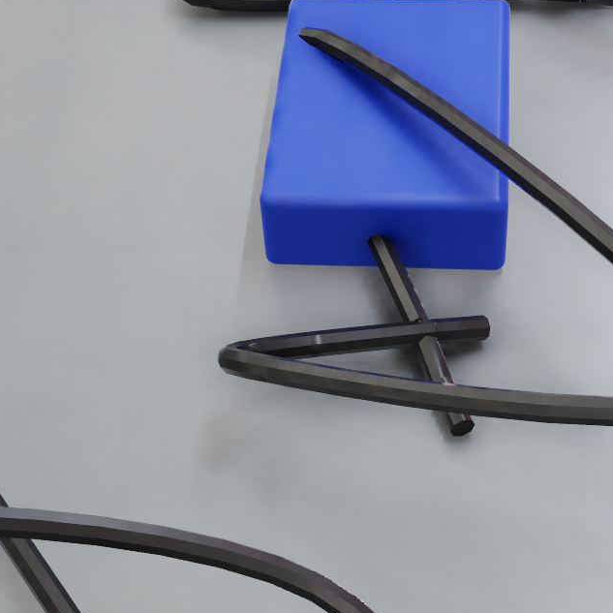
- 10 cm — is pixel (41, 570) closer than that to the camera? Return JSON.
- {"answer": false}
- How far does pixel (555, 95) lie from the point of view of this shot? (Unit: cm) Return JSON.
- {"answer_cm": 43}
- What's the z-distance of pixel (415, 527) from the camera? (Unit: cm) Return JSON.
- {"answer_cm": 34}
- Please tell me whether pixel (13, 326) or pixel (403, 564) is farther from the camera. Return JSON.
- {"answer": "pixel (13, 326)"}
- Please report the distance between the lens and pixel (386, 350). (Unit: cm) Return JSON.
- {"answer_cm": 38}
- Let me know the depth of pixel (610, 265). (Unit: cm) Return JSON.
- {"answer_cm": 39}
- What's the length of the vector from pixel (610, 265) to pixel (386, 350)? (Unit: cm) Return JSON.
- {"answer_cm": 6}
